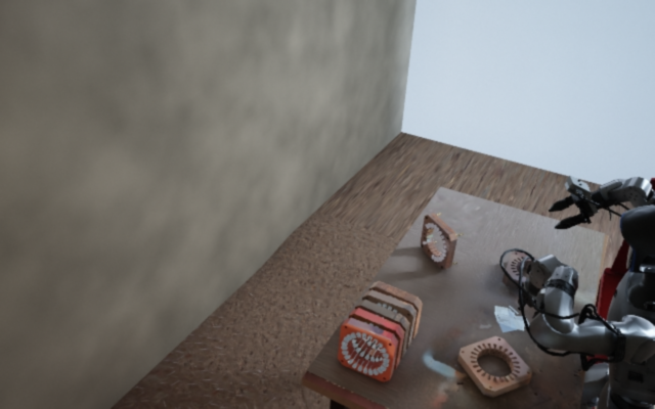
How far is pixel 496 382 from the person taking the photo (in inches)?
45.40

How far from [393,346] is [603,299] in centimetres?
129.7

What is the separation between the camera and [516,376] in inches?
46.27

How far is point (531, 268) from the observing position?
3.782 ft

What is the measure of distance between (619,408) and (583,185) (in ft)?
1.835

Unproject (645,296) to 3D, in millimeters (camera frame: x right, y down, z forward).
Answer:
(658, 190, 1078)

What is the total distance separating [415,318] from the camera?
1.206 meters

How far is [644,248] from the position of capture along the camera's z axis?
3.331 ft

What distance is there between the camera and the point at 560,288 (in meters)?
1.035

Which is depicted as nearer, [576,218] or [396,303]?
[396,303]

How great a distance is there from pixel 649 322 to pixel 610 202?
0.416 metres

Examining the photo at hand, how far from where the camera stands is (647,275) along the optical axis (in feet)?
3.527

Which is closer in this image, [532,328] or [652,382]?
[532,328]

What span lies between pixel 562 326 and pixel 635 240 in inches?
9.14

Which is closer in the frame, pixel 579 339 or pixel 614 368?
pixel 579 339

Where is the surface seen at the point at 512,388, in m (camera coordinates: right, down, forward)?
(0.411, 0.409, 1.160)

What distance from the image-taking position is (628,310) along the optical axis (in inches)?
42.53
